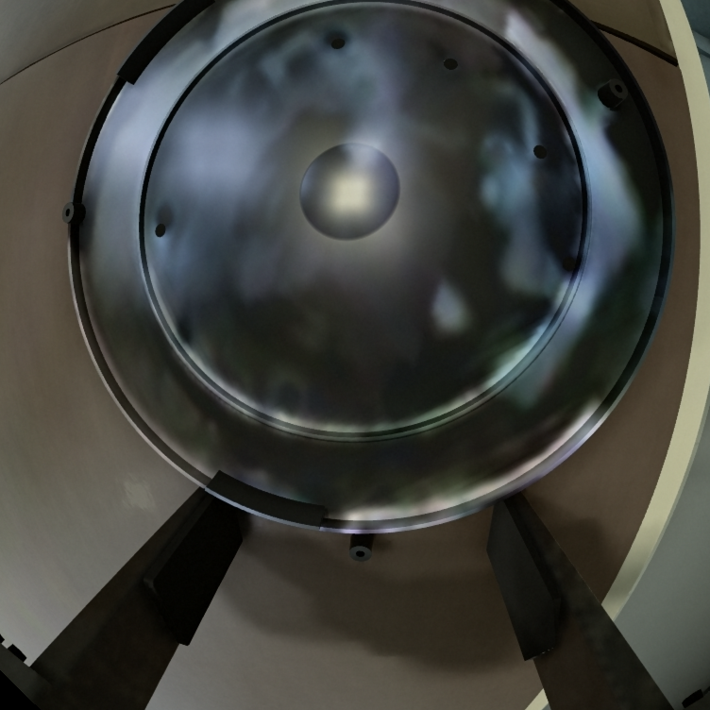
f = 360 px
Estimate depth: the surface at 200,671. Around 15.7 cm.
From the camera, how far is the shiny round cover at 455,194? Around 8.7 cm.
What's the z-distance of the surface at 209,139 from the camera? Around 9.0 cm.
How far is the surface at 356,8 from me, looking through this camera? Around 7.6 cm.
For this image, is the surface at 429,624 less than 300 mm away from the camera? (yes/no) Yes.
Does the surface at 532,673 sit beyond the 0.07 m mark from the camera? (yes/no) Yes.
